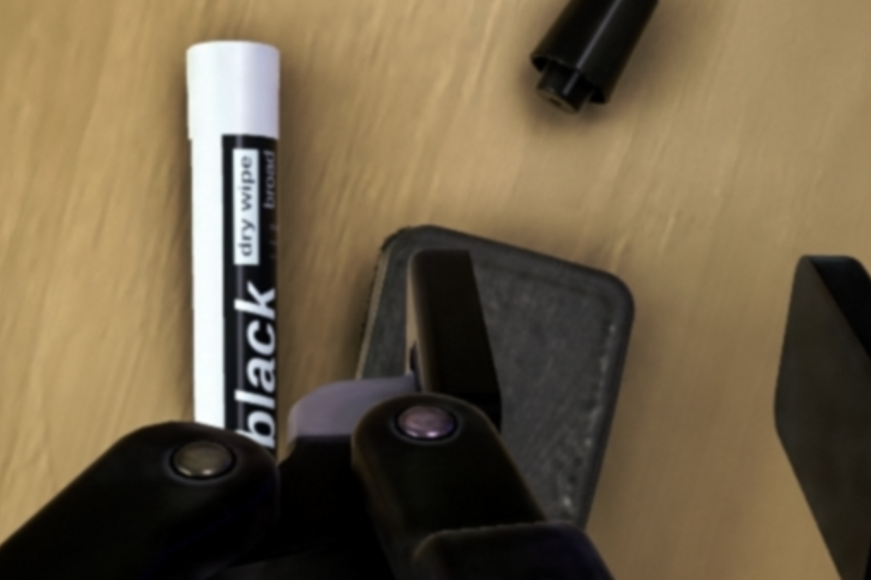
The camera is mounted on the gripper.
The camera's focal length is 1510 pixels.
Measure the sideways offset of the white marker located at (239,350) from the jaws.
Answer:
left: 2.1 inches
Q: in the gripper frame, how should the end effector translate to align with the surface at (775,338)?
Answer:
right: 2.1 inches, then down: 2.5 inches
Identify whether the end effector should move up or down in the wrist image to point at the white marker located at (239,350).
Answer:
down
